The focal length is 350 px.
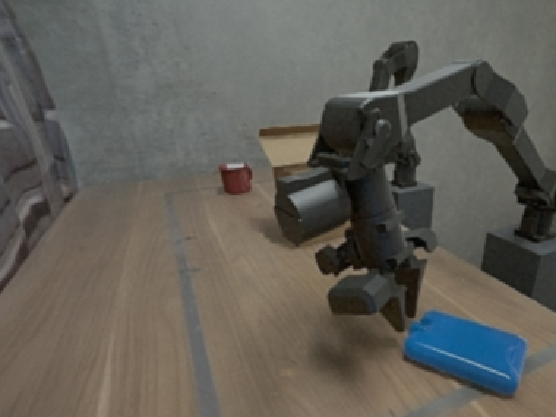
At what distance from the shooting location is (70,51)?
129.8 centimetres

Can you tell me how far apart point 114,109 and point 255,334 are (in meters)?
1.101

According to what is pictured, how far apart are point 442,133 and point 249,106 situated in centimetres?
94.5

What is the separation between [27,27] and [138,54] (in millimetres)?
257

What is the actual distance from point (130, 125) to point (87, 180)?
23.8 cm

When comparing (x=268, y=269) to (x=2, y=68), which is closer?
(x=268, y=269)

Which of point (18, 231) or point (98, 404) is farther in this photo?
point (18, 231)

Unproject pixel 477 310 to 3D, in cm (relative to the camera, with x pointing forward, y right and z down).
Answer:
(42.9, 29.2, 14.8)

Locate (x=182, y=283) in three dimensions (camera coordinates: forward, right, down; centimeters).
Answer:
(63.7, -14.6, 13.4)

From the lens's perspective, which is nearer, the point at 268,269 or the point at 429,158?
the point at 268,269

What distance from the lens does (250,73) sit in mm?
1411

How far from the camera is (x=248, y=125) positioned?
1.454m

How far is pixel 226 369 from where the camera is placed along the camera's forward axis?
41.3cm

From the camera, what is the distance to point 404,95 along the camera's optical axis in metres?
0.362

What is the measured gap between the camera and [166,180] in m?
1.395

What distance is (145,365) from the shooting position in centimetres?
44.7

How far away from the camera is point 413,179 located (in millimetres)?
1080

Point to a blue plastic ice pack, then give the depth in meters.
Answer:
[490, 365], 0.304 meters
